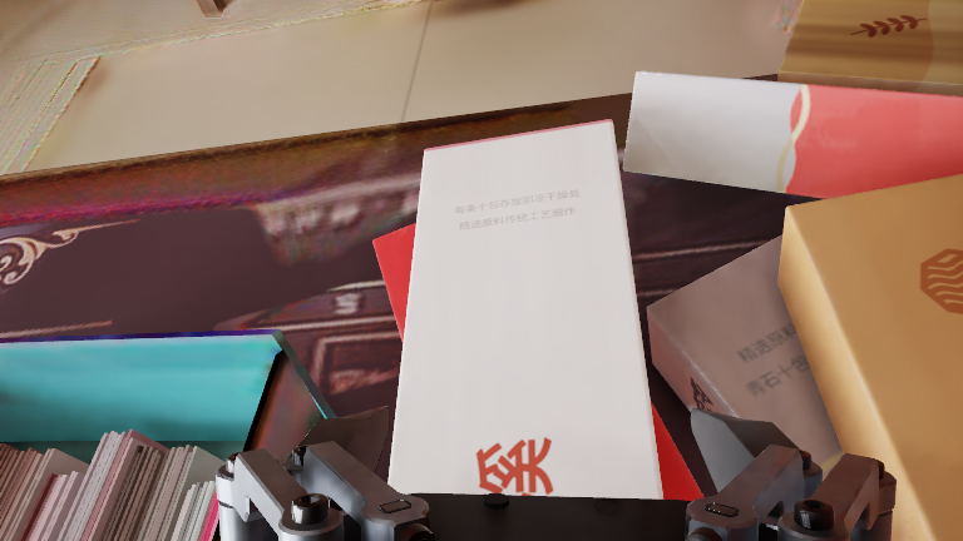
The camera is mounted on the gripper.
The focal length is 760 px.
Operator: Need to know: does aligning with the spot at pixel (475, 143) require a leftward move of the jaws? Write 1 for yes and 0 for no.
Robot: 1
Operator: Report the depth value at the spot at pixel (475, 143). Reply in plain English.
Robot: About 0.355 metres from the camera.
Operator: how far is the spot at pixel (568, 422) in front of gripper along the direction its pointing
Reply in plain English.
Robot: 0.020 metres from the fingertips.
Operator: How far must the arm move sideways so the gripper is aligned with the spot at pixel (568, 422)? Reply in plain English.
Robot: I'd say 0.011 metres to the right.
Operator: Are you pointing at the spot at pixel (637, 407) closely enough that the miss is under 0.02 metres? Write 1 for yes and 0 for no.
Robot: 0
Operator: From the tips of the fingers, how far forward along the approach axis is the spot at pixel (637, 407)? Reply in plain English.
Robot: The spot at pixel (637, 407) is 0.019 metres ahead.
